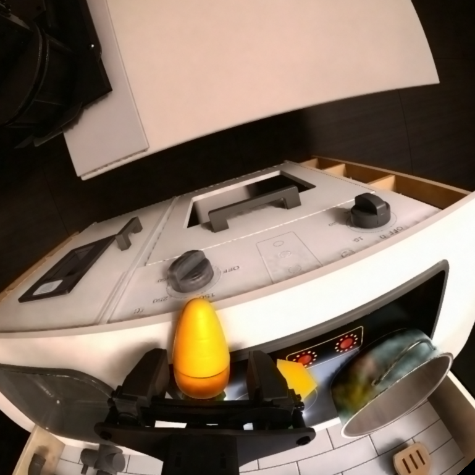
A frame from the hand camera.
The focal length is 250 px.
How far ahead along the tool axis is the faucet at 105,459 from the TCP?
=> 41mm
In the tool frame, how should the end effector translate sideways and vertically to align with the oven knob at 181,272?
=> Left by 24mm, up by 40mm
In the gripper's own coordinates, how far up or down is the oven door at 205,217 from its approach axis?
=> Up by 60mm
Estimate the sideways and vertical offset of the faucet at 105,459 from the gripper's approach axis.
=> Left by 150mm, down by 260mm
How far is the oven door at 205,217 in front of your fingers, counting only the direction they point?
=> 300mm
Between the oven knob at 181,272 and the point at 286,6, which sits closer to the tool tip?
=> The oven knob at 181,272
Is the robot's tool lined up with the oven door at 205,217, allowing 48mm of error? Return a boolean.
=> False
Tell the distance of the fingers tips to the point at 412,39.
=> 434mm
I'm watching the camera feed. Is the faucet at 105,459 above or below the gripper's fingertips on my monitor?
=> Below
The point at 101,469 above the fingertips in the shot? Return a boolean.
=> False
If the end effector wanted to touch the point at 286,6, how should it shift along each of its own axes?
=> Right by 83mm, up by 315mm, forward by 91mm
